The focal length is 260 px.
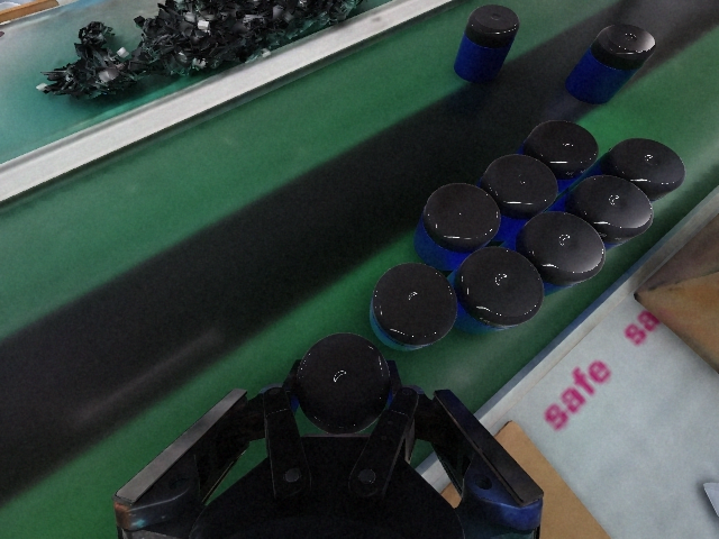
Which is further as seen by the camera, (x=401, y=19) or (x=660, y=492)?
(x=401, y=19)

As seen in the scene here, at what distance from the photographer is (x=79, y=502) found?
176 millimetres

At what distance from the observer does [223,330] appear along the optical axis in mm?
218

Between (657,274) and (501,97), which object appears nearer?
(657,274)

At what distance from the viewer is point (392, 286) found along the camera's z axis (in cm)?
17.5

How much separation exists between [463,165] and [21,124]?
1.658ft

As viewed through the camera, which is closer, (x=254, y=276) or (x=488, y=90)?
(x=254, y=276)

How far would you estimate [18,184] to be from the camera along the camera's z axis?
25.9 centimetres

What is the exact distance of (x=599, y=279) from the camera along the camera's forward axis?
0.770 feet

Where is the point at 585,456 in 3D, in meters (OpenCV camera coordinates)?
(0.154, 0.127, 0.175)

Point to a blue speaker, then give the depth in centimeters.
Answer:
(337,383), 15.4 centimeters

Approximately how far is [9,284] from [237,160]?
0.765 feet

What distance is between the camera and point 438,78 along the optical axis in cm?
33.5

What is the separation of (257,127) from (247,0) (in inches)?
8.45

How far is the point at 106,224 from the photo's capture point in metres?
0.256

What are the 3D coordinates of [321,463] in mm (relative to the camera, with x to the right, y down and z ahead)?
(-14, 74, 97)

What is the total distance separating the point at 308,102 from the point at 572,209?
1.000 feet

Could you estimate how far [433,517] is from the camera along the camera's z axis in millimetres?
79
